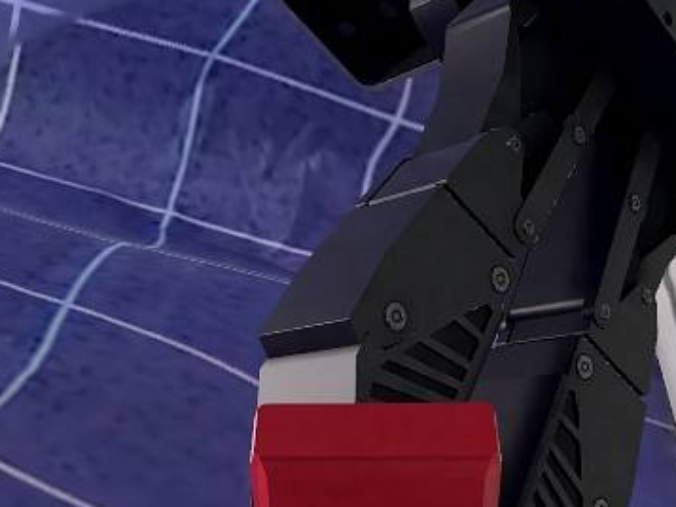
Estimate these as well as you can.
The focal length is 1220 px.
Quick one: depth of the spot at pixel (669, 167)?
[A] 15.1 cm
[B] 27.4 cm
[B]
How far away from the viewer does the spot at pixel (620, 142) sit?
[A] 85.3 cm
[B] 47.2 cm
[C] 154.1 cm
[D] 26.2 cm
[D]
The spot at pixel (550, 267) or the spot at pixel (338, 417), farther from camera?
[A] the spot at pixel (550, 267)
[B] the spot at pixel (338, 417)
[A]
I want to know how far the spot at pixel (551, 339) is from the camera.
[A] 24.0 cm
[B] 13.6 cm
[A]
